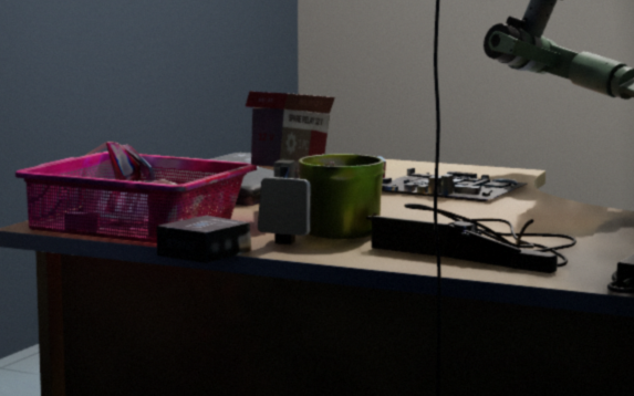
Could you estimate how far the crumpled packet at (133, 169) is from the camera, in metres? Leave out the unit.
2.3
Of the pink plastic basket at (194, 188) and the dark grey motherboard at (454, 190), is the latter farther from the camera? True or false?
true
In this image, is the long black bar at (469, 243) over 0.88 m away from the camera? True or false?
true
